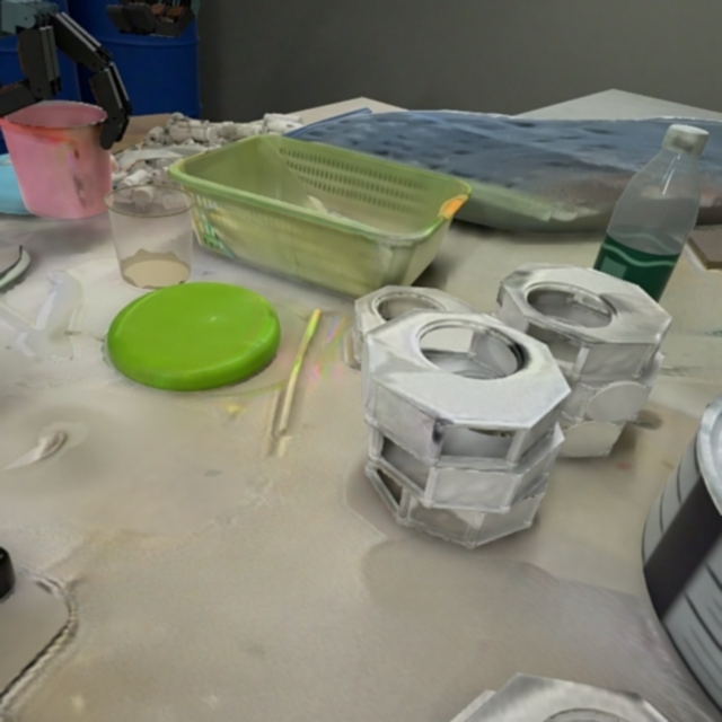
**Question:** distance from camera to the surface at (659, 331)?
**Answer:** about 41.8cm

**Question:** What's the camera's distance to the surface at (329, 635)?
**Answer:** about 31.7cm

**Question:** I want to know how far the green plastic basket near (234, 194) is from the green round disc near (178, 345).
**Answer:** about 18.0cm

**Question:** Can you tell me whether the green plastic basket near (234, 194) or the water bottle near (656, 252) is closer to the camera?
**Answer:** the water bottle

**Question:** Estimate the camera's range to the clear plastic cup near (146, 238).
**Answer:** about 54.8cm

**Question:** Can you tell me which is farther away, the surface at (648, 71) or the green round disc near (178, 345)?
**Answer:** the surface at (648, 71)

**Question:** How far back from the lens is the surface at (53, 546)?
**Answer:** about 34.2cm

